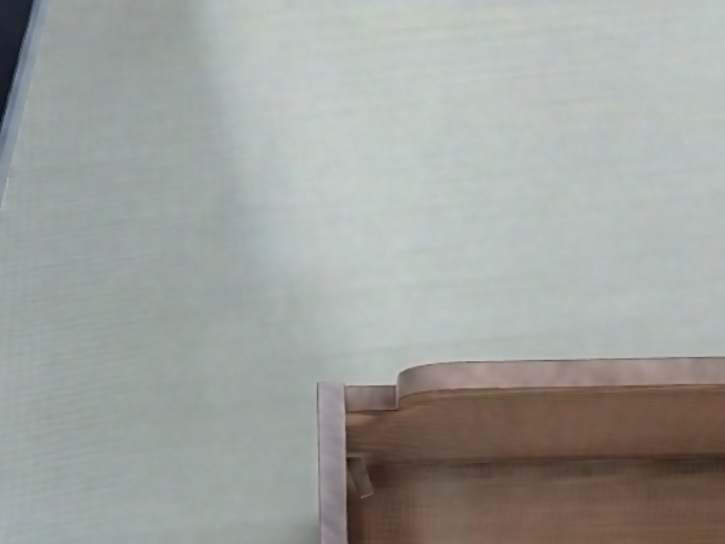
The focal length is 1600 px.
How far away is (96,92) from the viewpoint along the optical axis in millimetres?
331

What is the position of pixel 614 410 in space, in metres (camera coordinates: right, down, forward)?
(0.029, 0.016, 0.184)

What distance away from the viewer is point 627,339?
31.9 cm

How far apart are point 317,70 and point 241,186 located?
29 mm

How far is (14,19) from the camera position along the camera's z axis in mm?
199

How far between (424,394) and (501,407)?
0.045ft

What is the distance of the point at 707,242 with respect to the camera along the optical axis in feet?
1.063

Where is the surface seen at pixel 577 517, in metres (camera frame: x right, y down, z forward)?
(0.031, 0.035, 0.230)

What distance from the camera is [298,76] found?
0.332 m

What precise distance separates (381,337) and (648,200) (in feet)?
0.202

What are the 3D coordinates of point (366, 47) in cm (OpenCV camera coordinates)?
(0.1, -4.7, 33.4)

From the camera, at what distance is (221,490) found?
31.2cm

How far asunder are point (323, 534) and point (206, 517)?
143 mm

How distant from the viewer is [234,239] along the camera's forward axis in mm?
324

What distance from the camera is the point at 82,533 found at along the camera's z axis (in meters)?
0.310

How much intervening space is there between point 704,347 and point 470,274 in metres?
0.049

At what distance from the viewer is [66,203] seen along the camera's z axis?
12.82 inches

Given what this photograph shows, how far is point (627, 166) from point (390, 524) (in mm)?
124
